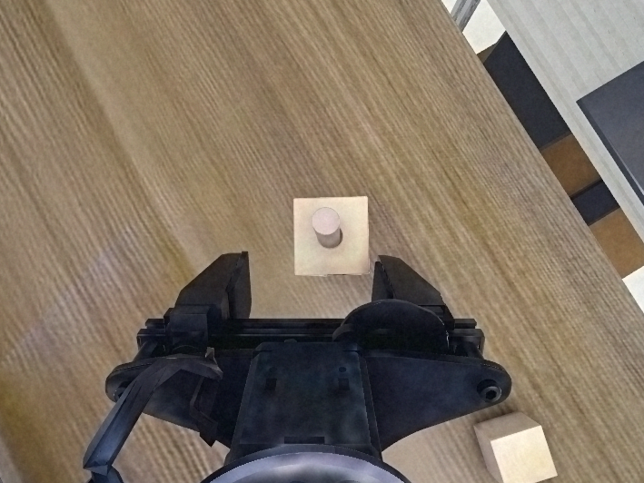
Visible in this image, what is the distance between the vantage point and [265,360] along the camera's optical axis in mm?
108

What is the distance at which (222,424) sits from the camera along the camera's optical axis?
11.9 centimetres

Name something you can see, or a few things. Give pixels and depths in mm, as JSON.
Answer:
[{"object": "thin wooden rod", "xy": [330, 236], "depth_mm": 149}, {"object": "light wooden cube", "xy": [526, 451], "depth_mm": 259}]

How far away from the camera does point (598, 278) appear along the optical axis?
11.69 inches

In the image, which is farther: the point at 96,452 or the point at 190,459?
the point at 190,459

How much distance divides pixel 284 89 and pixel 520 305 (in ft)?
0.687

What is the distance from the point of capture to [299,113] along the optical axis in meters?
0.305

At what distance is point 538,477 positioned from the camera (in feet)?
0.846

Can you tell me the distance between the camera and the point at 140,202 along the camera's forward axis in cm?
29.9

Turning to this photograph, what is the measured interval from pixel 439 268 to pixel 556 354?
0.092 meters

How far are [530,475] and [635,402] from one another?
92 mm

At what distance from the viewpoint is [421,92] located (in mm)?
306

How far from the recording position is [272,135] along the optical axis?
303 mm

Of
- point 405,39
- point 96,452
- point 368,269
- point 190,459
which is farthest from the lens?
point 405,39

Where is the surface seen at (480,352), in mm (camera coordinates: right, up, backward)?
(44, -31, -127)

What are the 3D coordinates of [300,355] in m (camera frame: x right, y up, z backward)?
(-0.005, -0.028, -0.110)

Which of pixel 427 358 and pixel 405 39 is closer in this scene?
pixel 427 358

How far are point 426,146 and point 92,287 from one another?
9.33 inches
